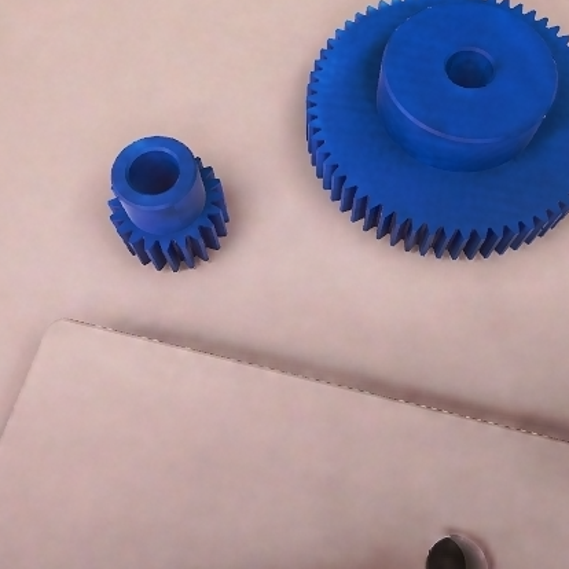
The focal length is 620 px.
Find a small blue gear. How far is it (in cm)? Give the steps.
Position in the image: (166, 186)
Opposite edges: (133, 142), (196, 255)
Apparent span = √((196 − 133)² + (255 − 142)²) = 129 px
Actual span ≈ 2.5 cm
Distance = focal length × actual span / apparent span = 620 × 2.5 / 129 = 12.0 cm
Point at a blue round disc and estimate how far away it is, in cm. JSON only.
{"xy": [470, 95], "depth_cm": 11.5}
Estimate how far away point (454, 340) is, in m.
0.119
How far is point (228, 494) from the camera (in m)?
0.096
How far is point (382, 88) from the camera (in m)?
0.118
